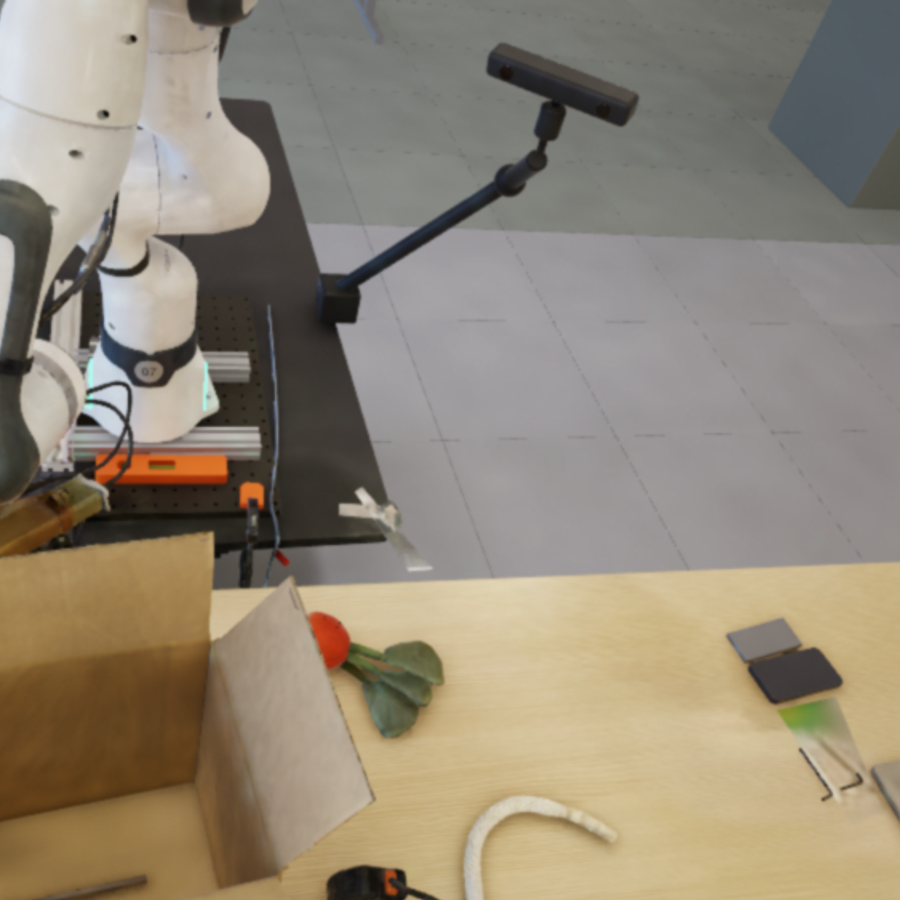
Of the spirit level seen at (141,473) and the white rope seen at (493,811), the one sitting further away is the spirit level.
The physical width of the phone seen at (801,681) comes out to 0.062m.
